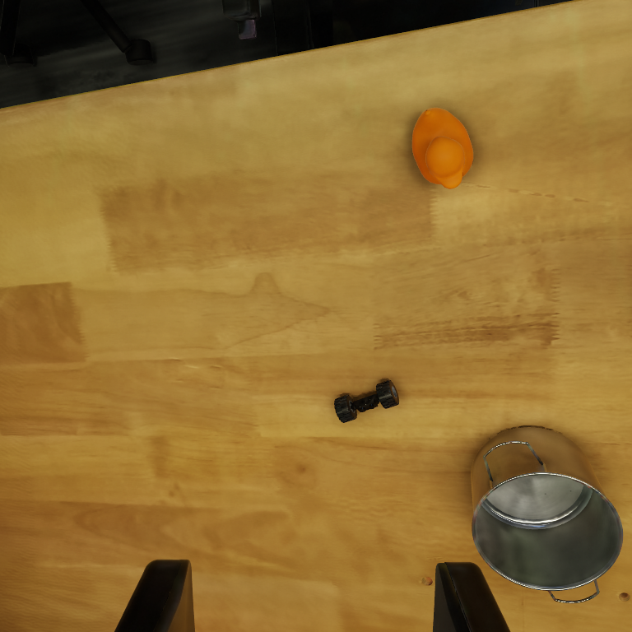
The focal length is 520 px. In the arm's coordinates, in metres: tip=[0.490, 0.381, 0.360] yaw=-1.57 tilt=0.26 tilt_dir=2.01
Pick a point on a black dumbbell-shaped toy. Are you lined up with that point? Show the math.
Black dumbbell-shaped toy: at (347, 405)
Where the gripper would land: (411, 264)
Gap right in the image ≈ -0.043 m
Gap up in the image ≈ -0.113 m
Image right, in the arm's axes = (cos(yaw), sin(yaw)) = (cos(-1.57), sin(-1.57)) = (0.001, -1.000)
Image up, in the arm's axes = (-sin(yaw), cos(yaw)) = (1.000, 0.001)
Move = gap right × image right + gap up × image up = -0.043 × (0.001, -1.000) + (-0.113) × (1.000, 0.001) = (-0.113, 0.043) m
Goal = tip + move = (0.490, 0.381) + (-0.113, 0.043) = (0.377, 0.424) m
Length of the move = √((-0.113)² + 0.043²) = 0.121 m
Lined up (within 0.02 m)? 0.121 ≥ 0.02, so no
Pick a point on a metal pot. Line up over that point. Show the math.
Metal pot: at (544, 546)
Where the gripper would land: (411, 264)
Gap right in the image ≈ 0.113 m
Gap up in the image ≈ -0.210 m
Image right, in the arm's axes = (cos(yaw), sin(yaw)) = (cos(-1.57), sin(-1.57)) = (0.001, -1.000)
Image up, in the arm's axes = (-sin(yaw), cos(yaw)) = (1.000, 0.001)
Move = gap right × image right + gap up × image up = 0.113 × (0.001, -1.000) + (-0.210) × (1.000, 0.001) = (-0.210, -0.113) m
Goal = tip + move = (0.490, 0.381) + (-0.210, -0.113) = (0.280, 0.268) m
Length of the move = √((-0.210)² + (-0.113)²) = 0.238 m
Lined up already (within 0.02 m)? 0.238 ≥ 0.02, so no
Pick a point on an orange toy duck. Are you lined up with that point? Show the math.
Orange toy duck: at (443, 163)
Where the gripper would land: (411, 264)
Gap right in the image ≈ 0.018 m
Gap up in the image ≈ 0.072 m
Image right, in the arm's axes = (cos(yaw), sin(yaw)) = (cos(-1.57), sin(-1.57)) = (0.001, -1.000)
Image up, in the arm's axes = (-sin(yaw), cos(yaw)) = (1.000, 0.001)
Move = gap right × image right + gap up × image up = 0.018 × (0.001, -1.000) + 0.072 × (1.000, 0.001) = (0.072, -0.018) m
Goal = tip + move = (0.490, 0.381) + (0.072, -0.018) = (0.562, 0.363) m
Length of the move = √(0.072² + (-0.018)²) = 0.074 m
Lined up (within 0.02 m)? 0.074 ≥ 0.02, so no
